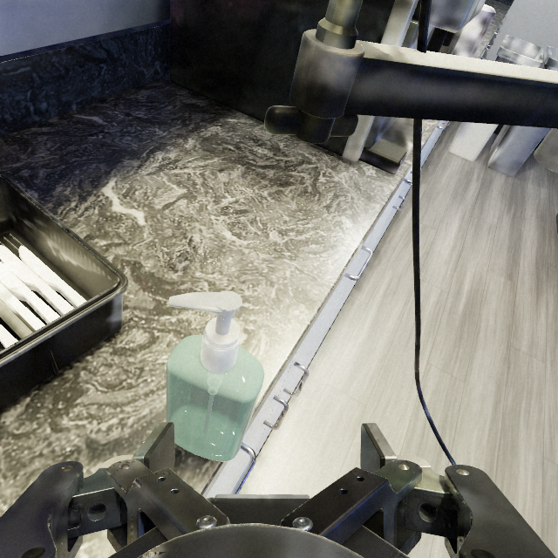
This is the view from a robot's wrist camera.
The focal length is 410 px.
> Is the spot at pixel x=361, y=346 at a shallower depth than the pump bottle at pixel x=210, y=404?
no
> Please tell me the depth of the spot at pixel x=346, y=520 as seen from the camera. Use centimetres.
10.3 centimetres
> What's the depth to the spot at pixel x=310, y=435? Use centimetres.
128.5 centimetres
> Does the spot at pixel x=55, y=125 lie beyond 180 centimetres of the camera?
no
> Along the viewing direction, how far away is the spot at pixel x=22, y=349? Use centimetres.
33.9 centimetres
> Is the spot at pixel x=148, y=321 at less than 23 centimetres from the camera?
no
